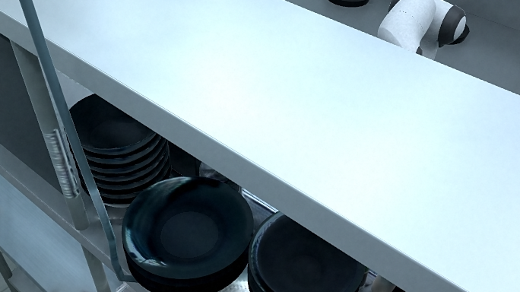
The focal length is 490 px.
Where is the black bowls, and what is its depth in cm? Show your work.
Position in the image: (220, 225)
Endpoints: (121, 227), (253, 227)
Apparent size = 253 − 121 = 132 px
Actual size ≈ 20.8 cm
Depth = focal length × actual size / apparent size = 490 × 20.8 / 132 = 77.2 cm
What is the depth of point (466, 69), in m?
2.40
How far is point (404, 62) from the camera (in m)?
0.56
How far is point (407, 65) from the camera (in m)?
0.56
